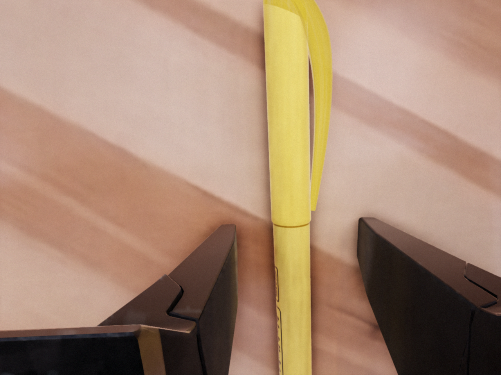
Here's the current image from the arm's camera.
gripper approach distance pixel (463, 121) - 0.2 inches.
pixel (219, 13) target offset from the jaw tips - Left 0.8 inches, up 2.3 inches, forward 0.6 inches.
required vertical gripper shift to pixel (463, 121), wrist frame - Up 1.3 inches.
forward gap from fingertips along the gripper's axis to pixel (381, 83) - 0.4 inches.
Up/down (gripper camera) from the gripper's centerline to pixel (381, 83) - Up.
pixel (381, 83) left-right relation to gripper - Right.
